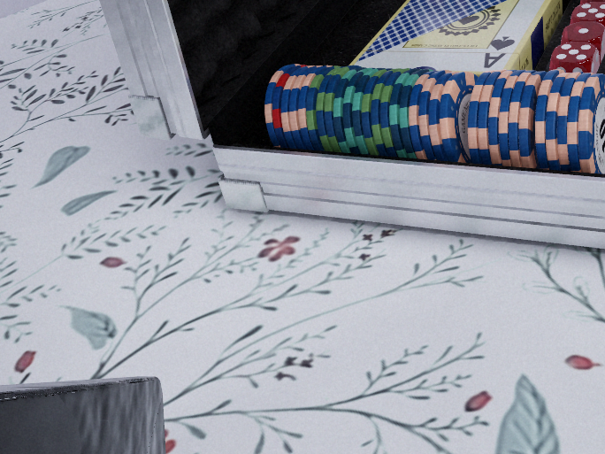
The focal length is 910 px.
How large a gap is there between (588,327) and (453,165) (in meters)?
0.066

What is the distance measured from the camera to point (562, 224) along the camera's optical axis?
0.924 ft

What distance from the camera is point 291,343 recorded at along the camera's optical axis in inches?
11.10

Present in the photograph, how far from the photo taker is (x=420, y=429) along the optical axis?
0.802 ft

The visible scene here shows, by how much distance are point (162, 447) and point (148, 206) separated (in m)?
0.272

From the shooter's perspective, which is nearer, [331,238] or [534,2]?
[331,238]

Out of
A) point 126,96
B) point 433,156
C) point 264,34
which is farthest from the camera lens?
point 126,96

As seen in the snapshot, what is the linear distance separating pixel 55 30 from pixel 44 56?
0.032 metres

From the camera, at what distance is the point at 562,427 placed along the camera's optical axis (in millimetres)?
234

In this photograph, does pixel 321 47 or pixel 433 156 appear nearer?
pixel 433 156

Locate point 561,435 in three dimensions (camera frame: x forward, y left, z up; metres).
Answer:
(0.232, -0.067, -0.054)

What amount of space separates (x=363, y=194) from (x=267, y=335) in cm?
6.0

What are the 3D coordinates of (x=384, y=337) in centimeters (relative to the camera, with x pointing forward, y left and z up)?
(27.5, -2.5, -3.3)

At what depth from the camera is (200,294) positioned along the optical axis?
0.311 meters

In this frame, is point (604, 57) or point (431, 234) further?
point (604, 57)

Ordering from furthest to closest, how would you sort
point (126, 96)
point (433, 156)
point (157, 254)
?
1. point (126, 96)
2. point (157, 254)
3. point (433, 156)

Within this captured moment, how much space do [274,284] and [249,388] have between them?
4.6 cm

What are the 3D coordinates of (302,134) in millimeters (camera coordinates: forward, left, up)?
(320, 0, 32)

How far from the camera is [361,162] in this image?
0.301 metres

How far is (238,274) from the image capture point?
1.033 feet

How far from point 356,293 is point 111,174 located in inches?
5.56

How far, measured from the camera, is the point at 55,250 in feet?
1.154

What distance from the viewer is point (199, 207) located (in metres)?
0.352
